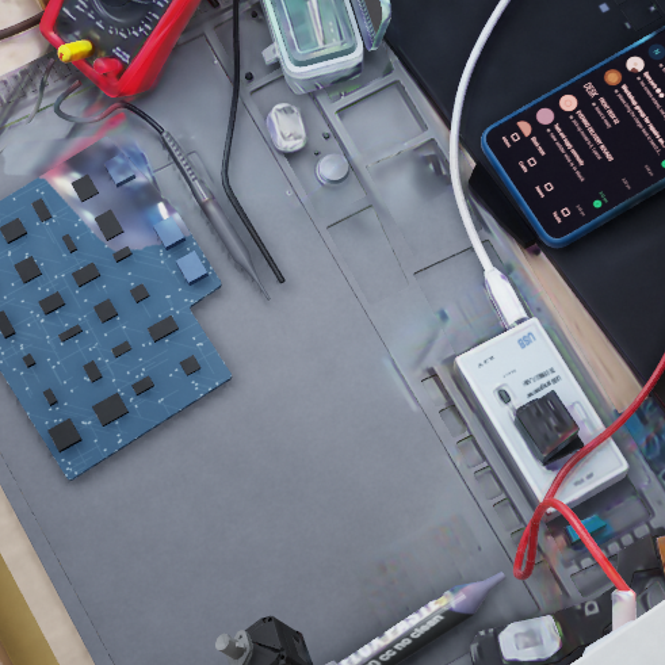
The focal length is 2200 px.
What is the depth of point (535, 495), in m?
1.129
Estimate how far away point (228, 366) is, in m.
1.173
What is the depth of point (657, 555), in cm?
113.9
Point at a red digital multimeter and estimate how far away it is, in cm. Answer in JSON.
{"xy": [100, 20], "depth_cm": 119.8}
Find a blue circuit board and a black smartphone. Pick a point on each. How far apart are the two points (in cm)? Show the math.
Blue circuit board: at (69, 305), depth ≈ 118.0 cm
Black smartphone: at (568, 153), depth ≈ 119.6 cm
Difference in the image plane ≈ 28.0 cm
Depth difference = 119.6 - 118.0 = 1.6 cm
Total distance = √(difference in the image plane² + depth difference²) = √(28.0² + 1.6²) = 28.0 cm
